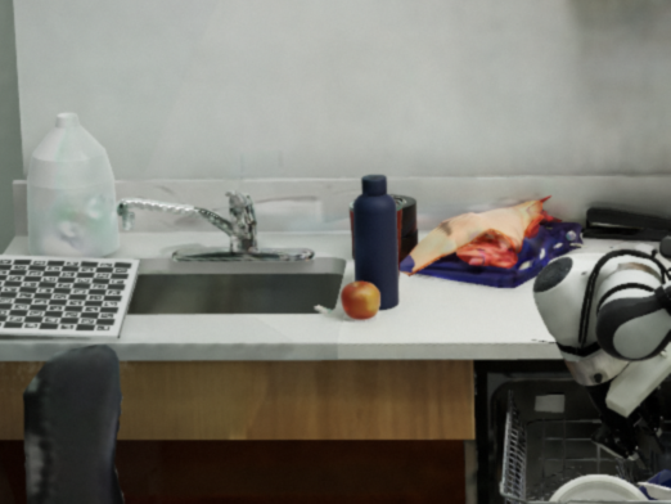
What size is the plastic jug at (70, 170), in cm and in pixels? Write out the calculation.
Actual size ≈ 25.5 cm
Opposite edges: (69, 113), (74, 257)
Size in the image = √((74 − 69)² + (257 − 113)²) = 144 px
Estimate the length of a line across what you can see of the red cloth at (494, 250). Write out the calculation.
Actual size ≈ 9.0 cm
Opposite edges: (462, 247), (513, 253)
Size in the image = √((513 − 462)² + (253 − 247)²) = 51 px
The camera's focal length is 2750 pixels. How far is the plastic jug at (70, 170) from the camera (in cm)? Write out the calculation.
Distance from the camera = focal length × actual size ÷ size in the image = 2750 × 25.5 ÷ 144 = 487.0 cm
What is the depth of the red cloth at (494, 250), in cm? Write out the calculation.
Distance from the camera = focal length × actual size ÷ size in the image = 2750 × 9.0 ÷ 51 = 485.3 cm
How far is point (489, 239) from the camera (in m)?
4.726
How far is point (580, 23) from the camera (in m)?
4.852
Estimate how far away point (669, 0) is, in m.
4.825
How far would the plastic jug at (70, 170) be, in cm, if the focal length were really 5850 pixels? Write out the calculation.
Distance from the camera = focal length × actual size ÷ size in the image = 5850 × 25.5 ÷ 144 = 1035.9 cm
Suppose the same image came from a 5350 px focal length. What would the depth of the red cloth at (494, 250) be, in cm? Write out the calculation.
Distance from the camera = focal length × actual size ÷ size in the image = 5350 × 9.0 ÷ 51 = 944.1 cm
